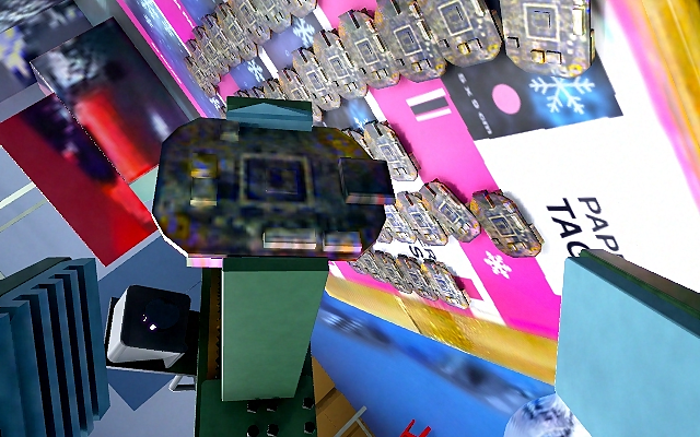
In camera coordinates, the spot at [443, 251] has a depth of 503 millimeters.
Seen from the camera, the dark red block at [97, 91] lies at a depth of 993 millimeters.
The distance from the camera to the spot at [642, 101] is 254 millimeters.
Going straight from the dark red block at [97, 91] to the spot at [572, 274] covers 1069 millimeters.
